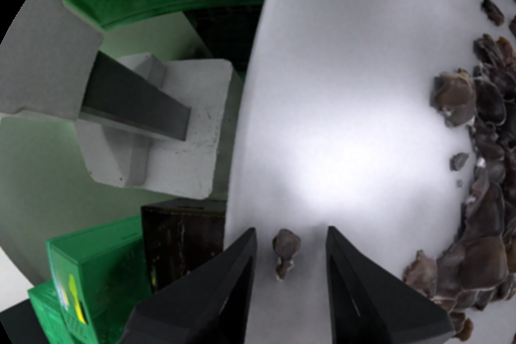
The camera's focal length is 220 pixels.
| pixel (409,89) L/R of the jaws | right |
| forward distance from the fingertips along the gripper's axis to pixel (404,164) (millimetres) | 28 |
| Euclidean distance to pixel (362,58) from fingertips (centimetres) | 12 |
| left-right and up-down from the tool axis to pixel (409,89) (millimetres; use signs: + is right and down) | [75, -74] |
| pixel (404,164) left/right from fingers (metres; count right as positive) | 0.07 |
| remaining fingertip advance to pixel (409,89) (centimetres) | 5 |
